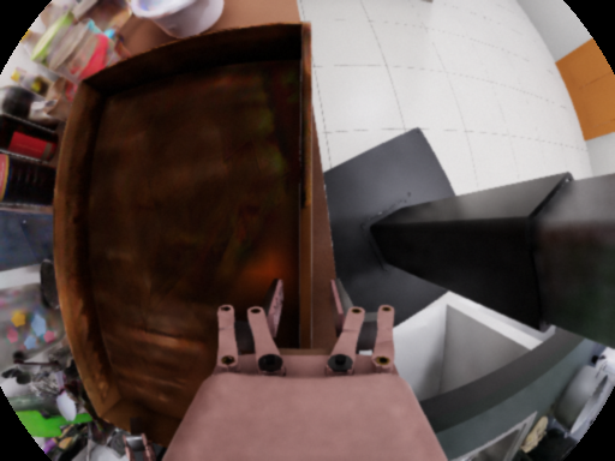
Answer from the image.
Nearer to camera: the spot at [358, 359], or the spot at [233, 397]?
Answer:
The spot at [233, 397]
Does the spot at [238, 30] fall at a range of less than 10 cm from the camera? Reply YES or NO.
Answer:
NO
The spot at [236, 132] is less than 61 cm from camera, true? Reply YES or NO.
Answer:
YES
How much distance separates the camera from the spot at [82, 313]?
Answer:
22.3 cm
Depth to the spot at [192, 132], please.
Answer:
25.1 cm
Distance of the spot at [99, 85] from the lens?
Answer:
21.3 cm
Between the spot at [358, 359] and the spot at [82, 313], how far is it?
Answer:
38.6 cm
